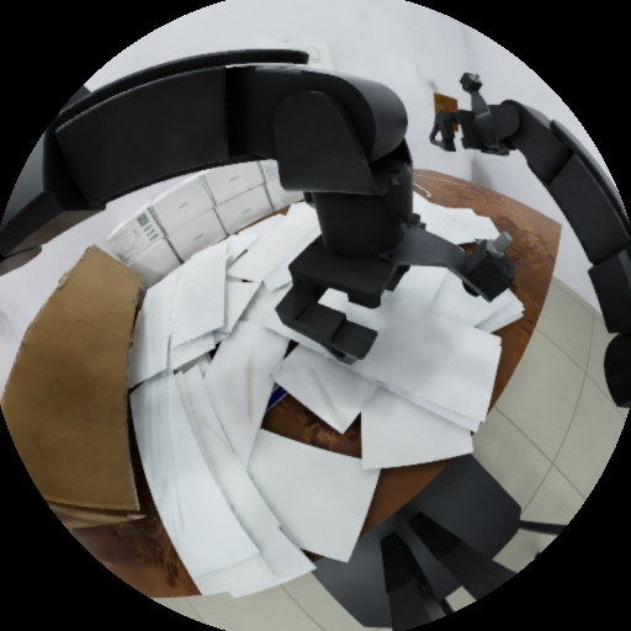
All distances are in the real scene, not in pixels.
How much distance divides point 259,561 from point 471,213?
2.034 feet

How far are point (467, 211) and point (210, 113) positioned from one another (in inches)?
19.45

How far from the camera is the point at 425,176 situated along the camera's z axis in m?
0.549

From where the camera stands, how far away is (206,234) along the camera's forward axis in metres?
0.486

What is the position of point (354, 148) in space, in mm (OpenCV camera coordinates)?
(16, -68, 73)

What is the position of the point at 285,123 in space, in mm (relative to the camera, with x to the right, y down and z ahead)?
(-14, -88, 77)

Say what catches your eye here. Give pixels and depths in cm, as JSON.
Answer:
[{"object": "large brown cardboard box", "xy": [88, 359], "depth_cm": 17.1}, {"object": "white product box", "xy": [171, 203], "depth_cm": 39.5}]

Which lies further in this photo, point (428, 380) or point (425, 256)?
point (428, 380)

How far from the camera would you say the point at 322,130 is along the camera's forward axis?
7.2 cm

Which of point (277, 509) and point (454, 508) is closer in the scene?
point (277, 509)

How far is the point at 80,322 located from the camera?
0.613 feet

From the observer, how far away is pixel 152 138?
0.072 metres

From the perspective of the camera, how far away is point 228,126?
0.100 metres

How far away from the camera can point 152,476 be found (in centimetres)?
16.4

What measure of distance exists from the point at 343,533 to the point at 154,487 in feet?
0.678

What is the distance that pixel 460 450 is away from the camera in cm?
13.7

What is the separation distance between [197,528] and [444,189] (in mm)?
790

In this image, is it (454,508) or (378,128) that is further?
(454,508)
